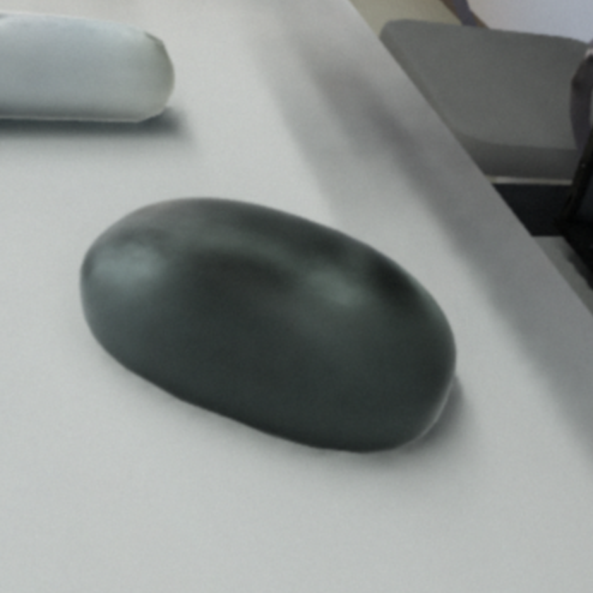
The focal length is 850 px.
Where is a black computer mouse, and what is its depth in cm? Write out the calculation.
Location: (220, 268)
Edge pixels: (89, 247), (448, 391)
Span in pixels = sqrt((448 - 89)^2 + (391 - 247)^2) = 387 px
Physical span ≈ 9.8 cm
Depth = focal length * physical span / span in pixels = 850 * 9.8 / 387 = 21.5 cm
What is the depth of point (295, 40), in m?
0.424
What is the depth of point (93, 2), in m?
0.407
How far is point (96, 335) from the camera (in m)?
0.218
